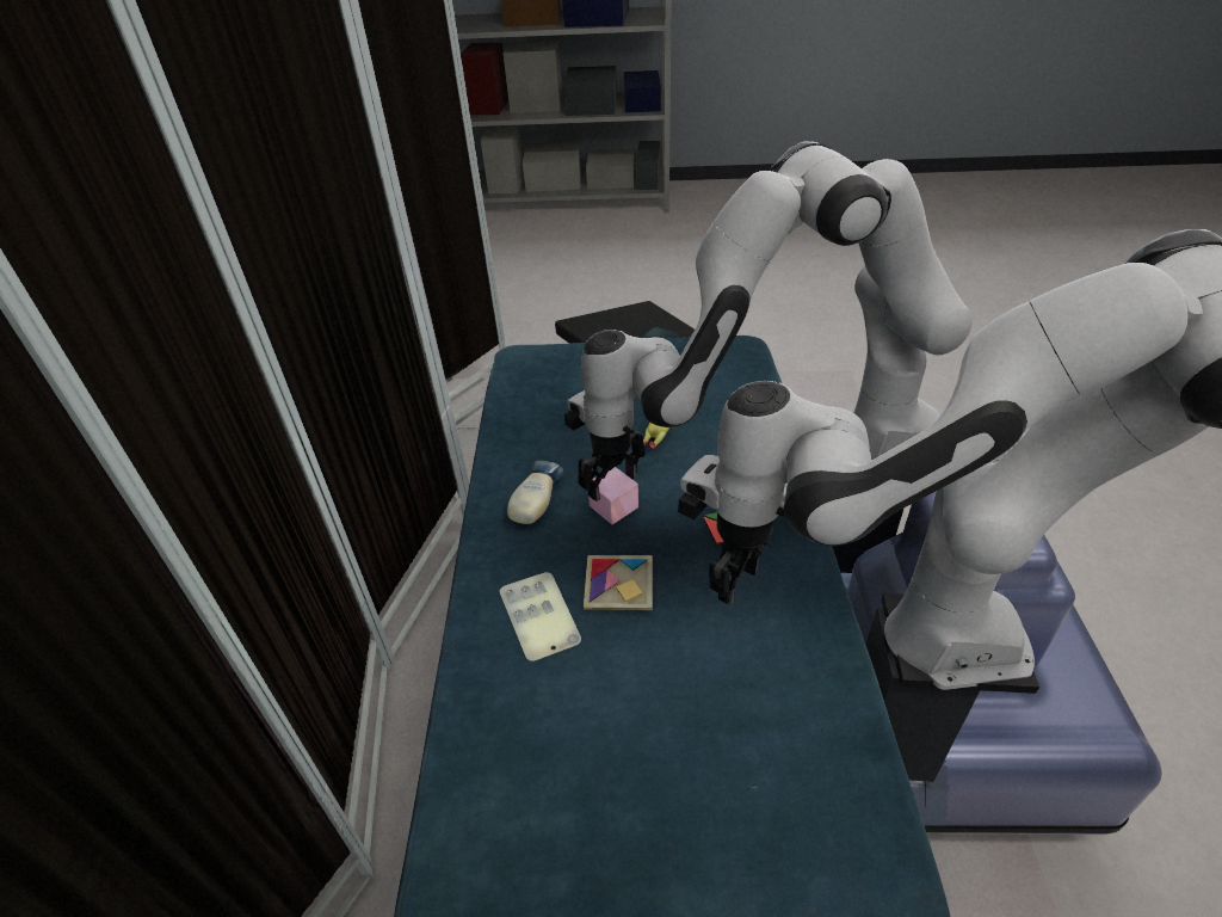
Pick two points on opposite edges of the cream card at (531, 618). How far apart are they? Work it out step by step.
Real size ≈ 9.8 cm
Opposite edges: (513, 626), (565, 605)
Size in pixels = sqrt((565 - 513)^2 + (626 - 605)^2) = 56 px
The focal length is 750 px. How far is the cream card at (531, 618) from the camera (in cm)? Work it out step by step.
Depth = focal length * real size / size in pixels = 750 * 9.8 / 56 = 131.3 cm
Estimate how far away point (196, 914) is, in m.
1.233
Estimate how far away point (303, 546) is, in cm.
155.4
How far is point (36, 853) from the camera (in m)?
0.950
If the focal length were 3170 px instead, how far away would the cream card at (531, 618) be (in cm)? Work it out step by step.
Depth = focal length * real size / size in pixels = 3170 * 9.8 / 56 = 554.8 cm
